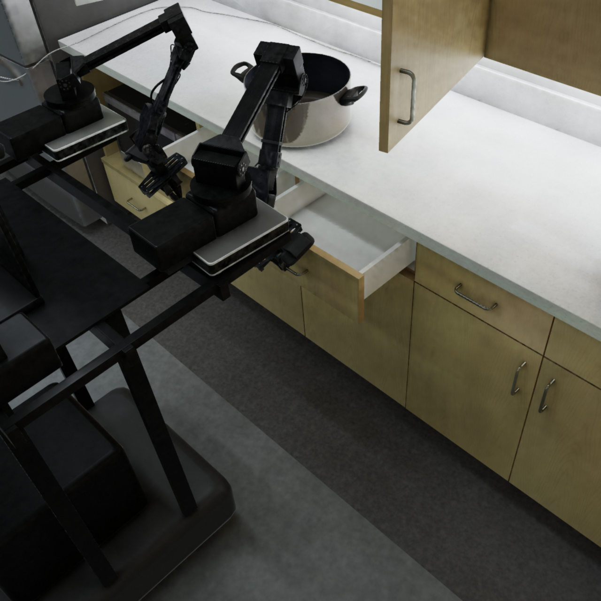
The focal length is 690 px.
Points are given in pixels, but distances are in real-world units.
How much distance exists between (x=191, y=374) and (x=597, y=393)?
1.424 metres

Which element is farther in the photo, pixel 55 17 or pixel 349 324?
pixel 55 17

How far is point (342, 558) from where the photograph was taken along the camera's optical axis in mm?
1969

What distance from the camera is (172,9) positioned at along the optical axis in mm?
1633

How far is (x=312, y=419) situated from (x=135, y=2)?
1.760m

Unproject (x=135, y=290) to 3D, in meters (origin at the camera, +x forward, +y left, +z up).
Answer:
(1.321, 0.315, 0.018)

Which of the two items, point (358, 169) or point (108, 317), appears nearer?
point (108, 317)

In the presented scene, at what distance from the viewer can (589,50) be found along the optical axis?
4.439 ft

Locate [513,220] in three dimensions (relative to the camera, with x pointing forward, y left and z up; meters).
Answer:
(1.640, -0.506, 0.190)

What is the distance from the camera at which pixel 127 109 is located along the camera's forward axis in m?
2.545

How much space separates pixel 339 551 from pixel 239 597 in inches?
12.02

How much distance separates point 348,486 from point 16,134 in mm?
1359

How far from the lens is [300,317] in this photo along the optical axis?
2.370 metres

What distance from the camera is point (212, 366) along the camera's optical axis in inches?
98.74

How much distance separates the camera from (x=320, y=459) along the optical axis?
2.204m

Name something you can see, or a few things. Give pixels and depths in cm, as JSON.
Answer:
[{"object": "cabinet door", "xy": [443, 29], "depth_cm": 130.2}]

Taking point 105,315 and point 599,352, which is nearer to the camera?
point 105,315

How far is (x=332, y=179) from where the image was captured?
5.926 ft
